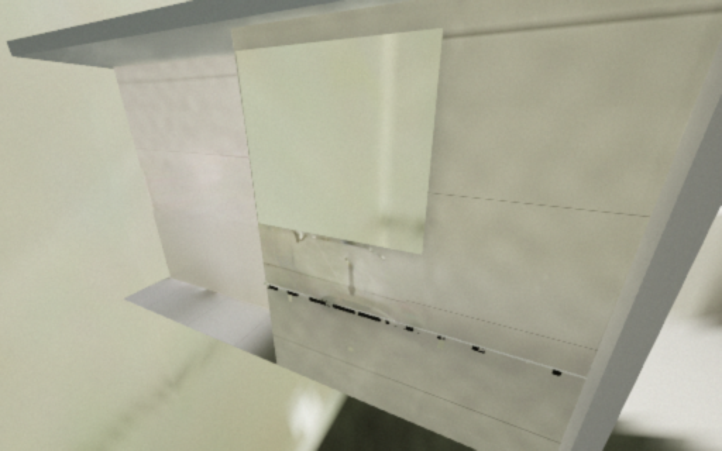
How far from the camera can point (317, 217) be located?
159.8cm

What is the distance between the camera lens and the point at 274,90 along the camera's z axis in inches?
56.99

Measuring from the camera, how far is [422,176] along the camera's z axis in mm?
1279

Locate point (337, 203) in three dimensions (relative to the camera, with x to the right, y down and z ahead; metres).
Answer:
(-0.124, -0.117, 1.513)

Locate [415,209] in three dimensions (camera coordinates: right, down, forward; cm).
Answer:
(25.7, -7.7, 134.4)

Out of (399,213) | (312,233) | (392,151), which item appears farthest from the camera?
(312,233)

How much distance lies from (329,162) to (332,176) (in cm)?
7.3

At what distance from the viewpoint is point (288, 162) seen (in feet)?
5.112

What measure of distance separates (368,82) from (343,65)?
0.143 meters

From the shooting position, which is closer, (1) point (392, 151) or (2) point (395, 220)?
(1) point (392, 151)

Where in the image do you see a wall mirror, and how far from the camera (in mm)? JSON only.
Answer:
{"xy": [303, 117], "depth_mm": 1428}

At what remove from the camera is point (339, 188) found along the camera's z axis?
4.849 ft

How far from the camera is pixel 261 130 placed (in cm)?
156.1

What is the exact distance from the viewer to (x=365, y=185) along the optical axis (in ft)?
4.623

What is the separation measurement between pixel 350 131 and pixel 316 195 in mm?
395

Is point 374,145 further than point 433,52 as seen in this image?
Yes

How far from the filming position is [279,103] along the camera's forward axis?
145.8 centimetres

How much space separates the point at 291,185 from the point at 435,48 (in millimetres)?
962
